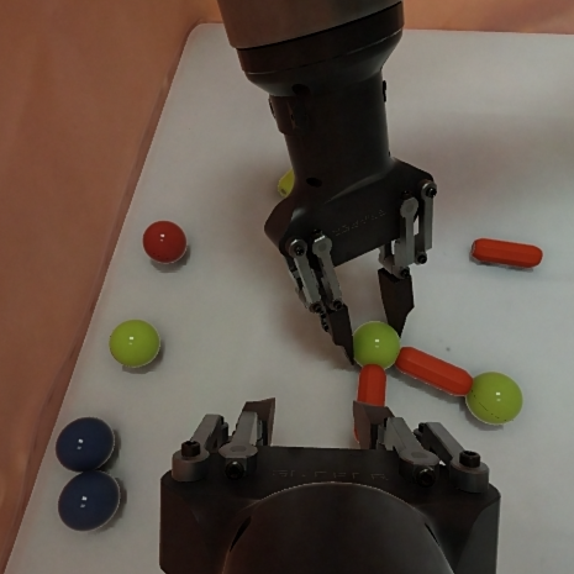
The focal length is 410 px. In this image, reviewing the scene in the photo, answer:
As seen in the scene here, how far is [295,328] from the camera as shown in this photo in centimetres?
31.7

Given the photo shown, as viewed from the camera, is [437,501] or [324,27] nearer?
[437,501]

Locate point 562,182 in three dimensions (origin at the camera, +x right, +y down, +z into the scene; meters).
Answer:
(0.245, -0.093, 0.371)

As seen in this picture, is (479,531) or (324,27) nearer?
(479,531)

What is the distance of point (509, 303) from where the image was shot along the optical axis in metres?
0.319

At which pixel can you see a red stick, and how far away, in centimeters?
[432,374], 26.9 centimeters

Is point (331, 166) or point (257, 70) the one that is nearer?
point (257, 70)

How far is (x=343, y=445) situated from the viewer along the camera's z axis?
0.904ft

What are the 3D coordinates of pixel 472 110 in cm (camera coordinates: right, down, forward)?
(18.3, -17.4, 41.7)

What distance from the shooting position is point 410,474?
111mm

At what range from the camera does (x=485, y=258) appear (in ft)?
1.073

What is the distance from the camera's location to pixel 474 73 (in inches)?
17.42

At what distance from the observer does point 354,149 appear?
186 millimetres

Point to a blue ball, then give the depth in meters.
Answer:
(98, 443), 0.257 meters

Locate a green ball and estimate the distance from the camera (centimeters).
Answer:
(133, 338), 28.4 centimeters

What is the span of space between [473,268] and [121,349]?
275 millimetres

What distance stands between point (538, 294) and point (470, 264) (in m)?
0.055

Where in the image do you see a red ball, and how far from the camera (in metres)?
(166, 251), 0.326 metres

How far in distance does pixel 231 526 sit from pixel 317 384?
0.208m

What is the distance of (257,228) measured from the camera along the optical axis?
36.3cm

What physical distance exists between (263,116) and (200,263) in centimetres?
17.7
